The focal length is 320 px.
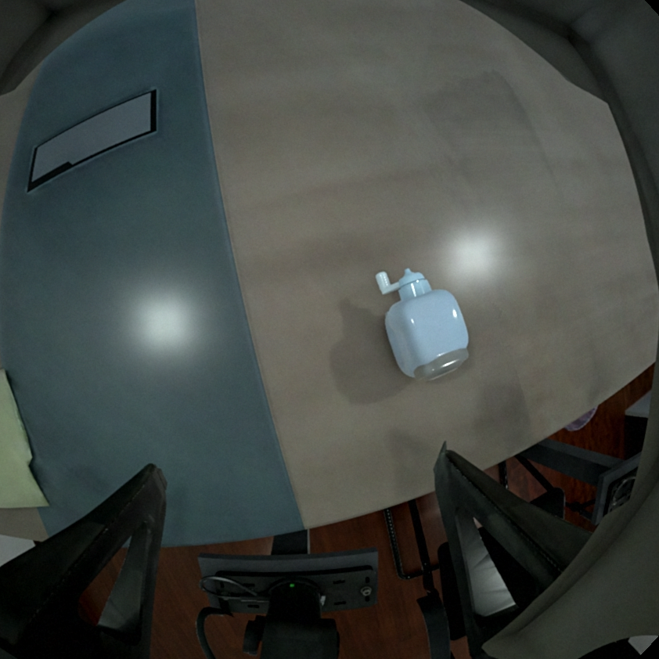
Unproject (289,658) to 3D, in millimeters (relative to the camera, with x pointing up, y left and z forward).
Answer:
(-280, 27, 171)

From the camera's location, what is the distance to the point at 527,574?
626mm

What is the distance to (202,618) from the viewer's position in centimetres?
24.8

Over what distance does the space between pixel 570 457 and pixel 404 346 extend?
1.920 feet

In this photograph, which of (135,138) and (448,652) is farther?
(448,652)

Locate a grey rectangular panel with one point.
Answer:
(132, 123)

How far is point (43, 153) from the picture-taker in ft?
1.10

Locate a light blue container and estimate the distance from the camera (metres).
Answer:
(430, 320), 0.264 metres

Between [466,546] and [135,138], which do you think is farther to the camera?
[135,138]

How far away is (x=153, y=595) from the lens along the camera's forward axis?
0.07m

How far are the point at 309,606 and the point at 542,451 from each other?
0.66 m

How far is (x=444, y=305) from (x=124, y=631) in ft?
0.95

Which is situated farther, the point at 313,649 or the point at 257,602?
the point at 257,602

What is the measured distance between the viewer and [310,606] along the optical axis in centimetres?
26.0

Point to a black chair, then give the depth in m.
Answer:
[446, 622], 0.441 m

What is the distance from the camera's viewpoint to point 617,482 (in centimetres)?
35.3

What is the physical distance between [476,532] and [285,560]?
0.33m

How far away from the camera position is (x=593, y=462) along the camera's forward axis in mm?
463

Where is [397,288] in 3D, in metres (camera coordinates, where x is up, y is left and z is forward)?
(0.038, -0.064, 0.298)

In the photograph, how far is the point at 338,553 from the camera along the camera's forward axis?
330 mm
